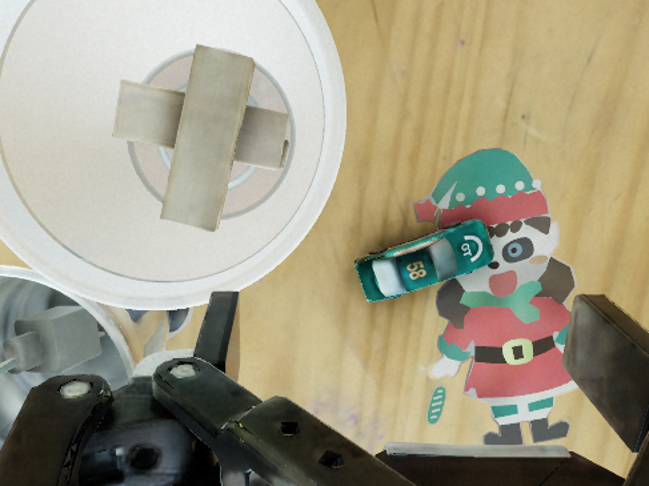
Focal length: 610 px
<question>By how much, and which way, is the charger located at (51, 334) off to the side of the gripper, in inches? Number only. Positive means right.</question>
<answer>-5.5</answer>
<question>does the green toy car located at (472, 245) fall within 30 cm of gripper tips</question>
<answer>yes</answer>
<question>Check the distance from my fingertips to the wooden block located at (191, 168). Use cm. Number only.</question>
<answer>12.6</answer>
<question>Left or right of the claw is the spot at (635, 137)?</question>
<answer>right</answer>
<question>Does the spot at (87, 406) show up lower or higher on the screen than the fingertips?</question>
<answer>lower</answer>
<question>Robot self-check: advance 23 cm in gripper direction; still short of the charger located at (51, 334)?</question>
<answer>no</answer>
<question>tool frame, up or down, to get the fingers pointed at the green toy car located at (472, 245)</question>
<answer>down</answer>
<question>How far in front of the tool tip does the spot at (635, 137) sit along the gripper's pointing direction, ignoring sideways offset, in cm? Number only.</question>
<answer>15.6</answer>
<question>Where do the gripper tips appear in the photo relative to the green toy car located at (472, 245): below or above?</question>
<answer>below</answer>
